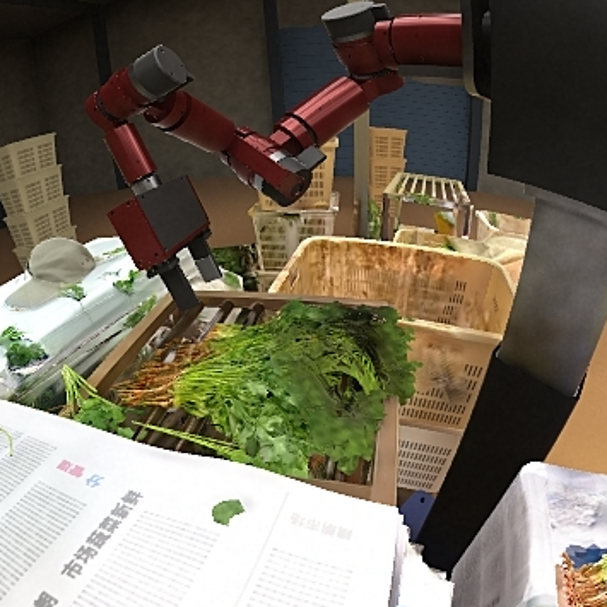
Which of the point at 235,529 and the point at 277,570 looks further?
the point at 235,529

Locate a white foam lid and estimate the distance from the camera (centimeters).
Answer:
(108, 308), 71.2 centimeters

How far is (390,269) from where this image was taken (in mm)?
1272

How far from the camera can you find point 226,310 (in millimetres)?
708

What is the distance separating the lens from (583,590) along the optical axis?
24.9 centimetres

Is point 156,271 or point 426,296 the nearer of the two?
point 156,271

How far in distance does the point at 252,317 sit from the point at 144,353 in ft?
1.32

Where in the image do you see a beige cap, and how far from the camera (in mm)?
(48,267), 689 mm

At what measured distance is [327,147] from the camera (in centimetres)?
176.4

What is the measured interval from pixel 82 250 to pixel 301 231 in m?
1.28

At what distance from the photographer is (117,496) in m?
0.19

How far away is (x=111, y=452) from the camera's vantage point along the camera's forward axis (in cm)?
22.7

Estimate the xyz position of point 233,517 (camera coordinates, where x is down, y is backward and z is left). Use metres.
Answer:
(0.115, -0.185, 0.037)

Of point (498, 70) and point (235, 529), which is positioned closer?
point (235, 529)

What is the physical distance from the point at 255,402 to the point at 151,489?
0.796 ft

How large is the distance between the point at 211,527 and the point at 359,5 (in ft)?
2.49

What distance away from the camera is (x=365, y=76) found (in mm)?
633

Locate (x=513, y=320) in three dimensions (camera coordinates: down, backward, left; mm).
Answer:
(11, -537, -322)

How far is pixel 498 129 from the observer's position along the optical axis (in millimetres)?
445
